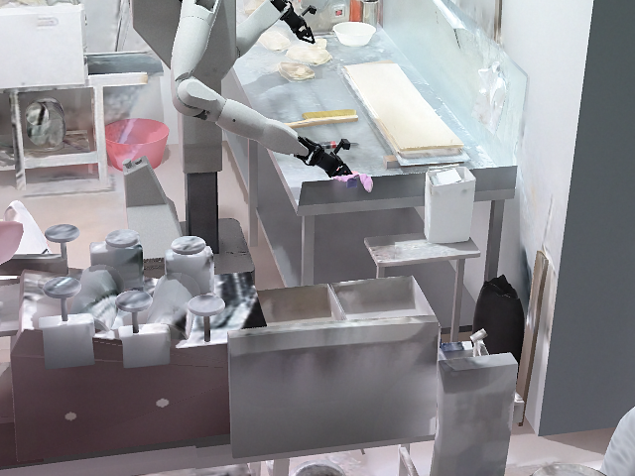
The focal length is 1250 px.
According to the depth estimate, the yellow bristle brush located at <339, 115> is 5.01 metres from the camera.
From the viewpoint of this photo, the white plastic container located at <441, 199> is 4.33 metres away.
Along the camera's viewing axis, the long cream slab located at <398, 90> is 5.19 metres out.
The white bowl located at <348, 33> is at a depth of 5.92 metres.
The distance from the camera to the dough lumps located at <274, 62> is 5.51 metres.
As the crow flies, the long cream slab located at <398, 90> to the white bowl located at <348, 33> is 0.83 metres.
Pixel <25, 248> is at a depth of 4.54 metres.
